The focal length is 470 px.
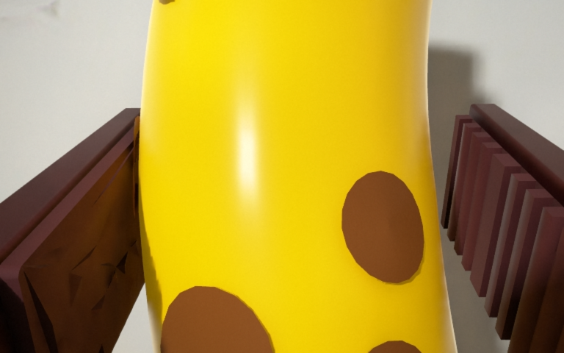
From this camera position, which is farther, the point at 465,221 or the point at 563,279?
the point at 465,221

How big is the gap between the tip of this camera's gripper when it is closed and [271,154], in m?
0.033

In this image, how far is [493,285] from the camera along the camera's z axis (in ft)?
0.199

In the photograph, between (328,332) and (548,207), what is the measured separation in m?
0.026

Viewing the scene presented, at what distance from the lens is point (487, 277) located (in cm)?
6.4

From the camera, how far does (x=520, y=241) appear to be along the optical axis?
53 mm

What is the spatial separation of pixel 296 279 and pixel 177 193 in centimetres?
1.7

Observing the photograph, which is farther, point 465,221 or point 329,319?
point 465,221

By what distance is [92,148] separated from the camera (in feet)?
0.204

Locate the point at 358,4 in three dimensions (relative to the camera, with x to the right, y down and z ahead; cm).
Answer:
(0.9, -2.0, 5.4)

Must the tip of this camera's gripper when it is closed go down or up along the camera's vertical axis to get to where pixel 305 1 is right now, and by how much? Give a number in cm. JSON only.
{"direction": "up", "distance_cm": 1.8}

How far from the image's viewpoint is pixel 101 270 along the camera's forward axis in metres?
0.055

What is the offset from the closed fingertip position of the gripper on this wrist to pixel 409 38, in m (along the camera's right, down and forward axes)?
(0.012, -0.016, -0.023)

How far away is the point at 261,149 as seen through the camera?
5.0 centimetres

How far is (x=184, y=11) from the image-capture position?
5.6cm

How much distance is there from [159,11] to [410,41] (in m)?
0.033

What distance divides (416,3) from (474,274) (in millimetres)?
38

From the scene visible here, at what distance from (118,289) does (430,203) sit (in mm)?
41

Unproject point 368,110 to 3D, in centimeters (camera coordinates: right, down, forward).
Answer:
(1.0, -0.7, 5.2)

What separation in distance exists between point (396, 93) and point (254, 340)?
0.032 meters

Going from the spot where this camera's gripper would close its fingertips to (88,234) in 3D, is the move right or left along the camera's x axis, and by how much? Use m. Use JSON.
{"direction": "left", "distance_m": 0.026}

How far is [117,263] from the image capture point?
0.198 ft

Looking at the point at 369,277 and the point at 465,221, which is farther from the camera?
the point at 465,221

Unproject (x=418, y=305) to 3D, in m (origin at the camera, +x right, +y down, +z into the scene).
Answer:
(0.015, 0.014, 0.051)

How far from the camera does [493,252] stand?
0.204 feet
